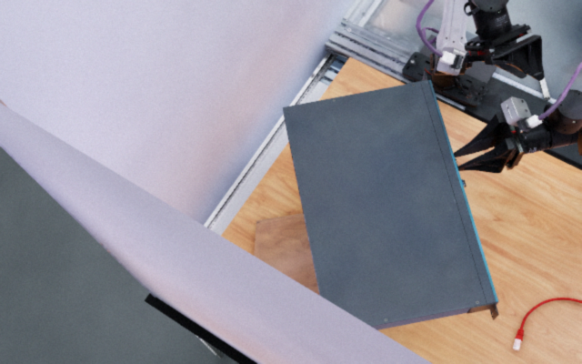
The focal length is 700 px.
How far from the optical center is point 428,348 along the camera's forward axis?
4.738 feet

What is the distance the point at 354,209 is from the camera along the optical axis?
4.079 ft

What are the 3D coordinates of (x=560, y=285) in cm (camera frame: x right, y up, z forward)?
(56.9, -21.8, 147.3)

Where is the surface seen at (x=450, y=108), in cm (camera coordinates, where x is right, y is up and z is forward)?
(38.2, 17.5, 166.9)

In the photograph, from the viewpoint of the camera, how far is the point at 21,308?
7.747ft

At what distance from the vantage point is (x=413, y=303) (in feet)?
3.839

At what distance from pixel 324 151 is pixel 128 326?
128.8 centimetres

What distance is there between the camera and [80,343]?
229.3 cm

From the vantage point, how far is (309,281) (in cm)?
151.0

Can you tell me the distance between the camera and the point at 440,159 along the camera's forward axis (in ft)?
4.172

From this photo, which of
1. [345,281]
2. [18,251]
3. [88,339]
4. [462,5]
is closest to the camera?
[345,281]

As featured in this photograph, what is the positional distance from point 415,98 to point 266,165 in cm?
46.5

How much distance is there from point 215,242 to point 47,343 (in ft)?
6.198

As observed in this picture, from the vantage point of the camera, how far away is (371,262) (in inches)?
47.35

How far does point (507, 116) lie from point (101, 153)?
2.196 ft

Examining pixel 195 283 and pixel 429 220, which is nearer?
pixel 195 283

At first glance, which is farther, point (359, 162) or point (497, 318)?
point (497, 318)
